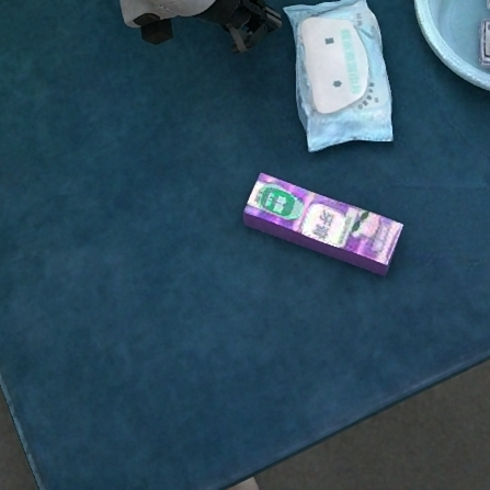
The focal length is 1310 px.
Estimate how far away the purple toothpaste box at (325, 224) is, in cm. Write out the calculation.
Real size ≈ 18.2 cm
Opposite edges: (250, 197), (394, 250)
Apparent size = √((394 − 250)² + (250 − 197)²) = 153 px
Distance = focal length × real size / apparent size = 1310 × 18.2 / 153 = 155.8 cm
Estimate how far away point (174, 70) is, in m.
1.657
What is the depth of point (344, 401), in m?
1.526
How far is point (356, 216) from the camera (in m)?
1.547
